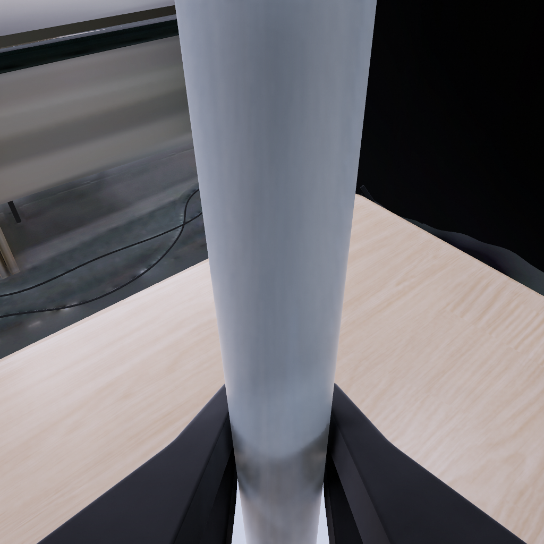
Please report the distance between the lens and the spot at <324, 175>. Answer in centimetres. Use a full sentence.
From where the picture was taken, the spot at <324, 175> is about 5.0 cm away.
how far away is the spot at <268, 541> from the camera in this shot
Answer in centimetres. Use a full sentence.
The z-distance from the camera to the spot at <268, 541> is 11.1 cm.
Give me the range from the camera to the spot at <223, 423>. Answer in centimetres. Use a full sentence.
In camera coordinates, the spot at <223, 423> has a depth of 8.6 cm.
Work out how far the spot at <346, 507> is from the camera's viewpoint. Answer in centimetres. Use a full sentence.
In this image, the depth of the spot at <346, 507> is roughly 9.5 cm.
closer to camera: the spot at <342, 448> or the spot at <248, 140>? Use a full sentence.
Measured from the camera, the closer of the spot at <342, 448> and the spot at <248, 140> is the spot at <248, 140>.
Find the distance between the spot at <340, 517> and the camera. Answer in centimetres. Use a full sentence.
Along the camera's viewing axis, the spot at <340, 517> is 9.4 cm out.
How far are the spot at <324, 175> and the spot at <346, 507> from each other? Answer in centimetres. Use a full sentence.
The 3D distance between the spot at <324, 175> and the spot at <346, 507> comes to 7.3 cm.
